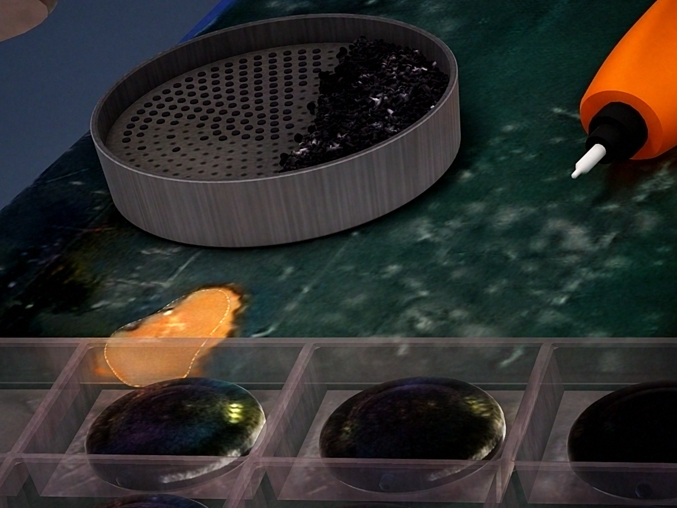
Estimate the depth separation of point 221,137 relative to point 107,433.
A) 12.8 centimetres
B) 8.2 centimetres
-> A
Distance of point 168,232 from camera < 100 centimetres?
A) Yes
B) No
-> A
how far point 168,232 from point 307,214
A) 9.3 centimetres
B) 19.8 centimetres
C) 4.3 centimetres
-> C
Give an estimate of the distance between point 438,377 and point 221,137.
A) 6.5 centimetres
B) 4.2 centimetres
C) 15.5 centimetres
D) 10.1 centimetres
-> C
How far is point 438,377 from me, looking through this camera?
A) 68.5 centimetres
B) 22.0 centimetres
C) 12.5 centimetres
D) 38.8 centimetres
-> A
